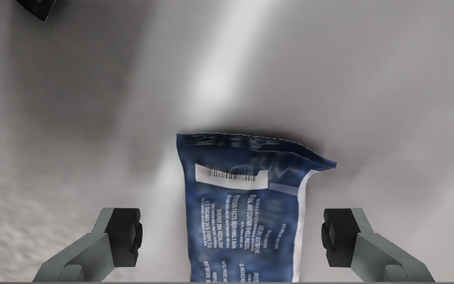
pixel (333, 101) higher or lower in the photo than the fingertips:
higher
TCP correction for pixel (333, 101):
right 0.043m, then up 0.044m
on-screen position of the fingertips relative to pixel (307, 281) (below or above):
above
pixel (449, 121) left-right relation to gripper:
right
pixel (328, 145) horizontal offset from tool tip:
right 0.043m
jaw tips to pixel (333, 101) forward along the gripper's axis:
0.023m
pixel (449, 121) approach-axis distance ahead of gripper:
0.022m
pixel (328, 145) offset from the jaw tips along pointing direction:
0.023m
